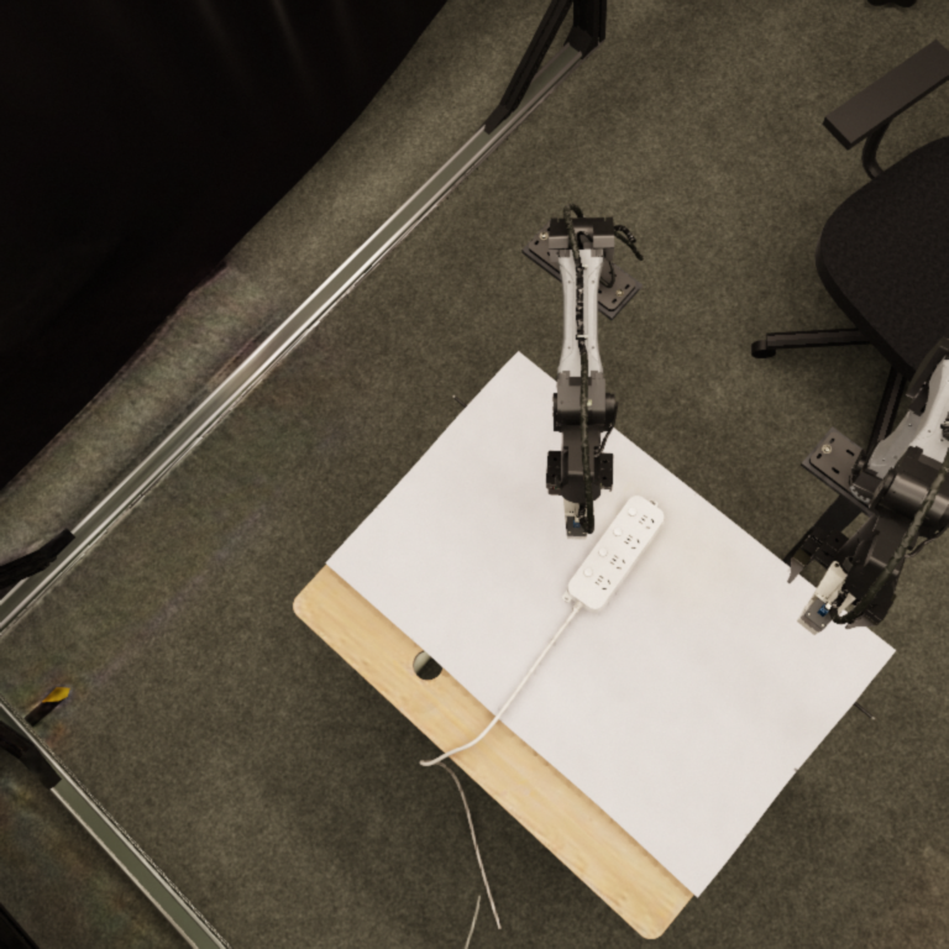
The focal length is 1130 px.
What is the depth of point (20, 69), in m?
1.947
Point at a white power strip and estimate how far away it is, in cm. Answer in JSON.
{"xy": [625, 545], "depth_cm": 187.2}
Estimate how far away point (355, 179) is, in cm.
288.9
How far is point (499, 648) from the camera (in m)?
1.874
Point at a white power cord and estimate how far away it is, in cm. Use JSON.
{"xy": [485, 879], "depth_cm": 239.9}
